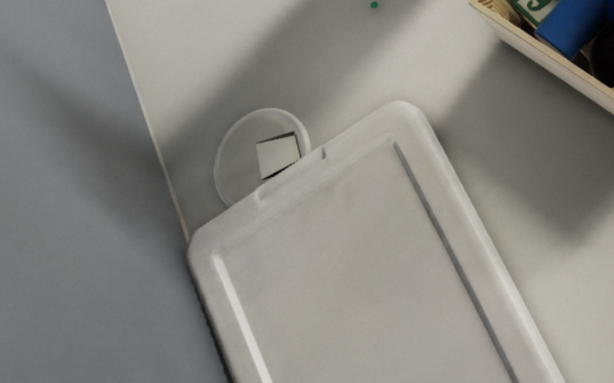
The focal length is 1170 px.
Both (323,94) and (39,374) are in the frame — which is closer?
(39,374)

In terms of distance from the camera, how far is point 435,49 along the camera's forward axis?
2.641 feet

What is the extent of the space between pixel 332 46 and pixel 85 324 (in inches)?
11.11

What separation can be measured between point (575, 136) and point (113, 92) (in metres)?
0.35

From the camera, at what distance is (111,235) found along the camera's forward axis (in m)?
0.78

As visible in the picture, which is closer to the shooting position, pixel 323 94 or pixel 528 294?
pixel 528 294

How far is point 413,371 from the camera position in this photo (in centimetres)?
74.0

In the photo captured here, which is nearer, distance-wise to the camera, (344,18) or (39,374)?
(39,374)

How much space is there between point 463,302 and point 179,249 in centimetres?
22.3

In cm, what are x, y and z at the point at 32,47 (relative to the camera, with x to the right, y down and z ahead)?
(-19.0, -10.0, 82.1)

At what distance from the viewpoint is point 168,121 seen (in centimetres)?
90.5

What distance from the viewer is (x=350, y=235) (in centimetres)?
78.7

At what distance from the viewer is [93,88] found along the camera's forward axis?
86.7 cm

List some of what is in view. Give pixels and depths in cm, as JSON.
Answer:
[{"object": "plastic bin lid", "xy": [439, 345], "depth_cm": 73.6}]

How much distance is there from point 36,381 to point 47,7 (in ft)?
1.13

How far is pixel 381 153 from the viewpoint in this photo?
0.79m

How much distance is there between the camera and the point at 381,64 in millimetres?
824

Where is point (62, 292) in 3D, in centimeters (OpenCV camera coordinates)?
(-14.3, 5.9, 69.3)
